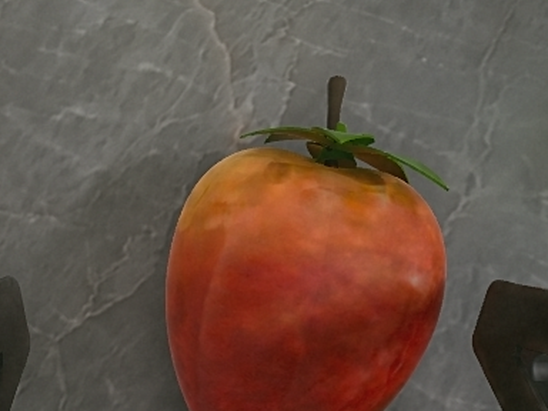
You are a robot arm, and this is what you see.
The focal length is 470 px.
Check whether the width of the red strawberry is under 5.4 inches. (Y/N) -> Y
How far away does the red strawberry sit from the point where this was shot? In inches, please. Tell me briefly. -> 3.2 inches.
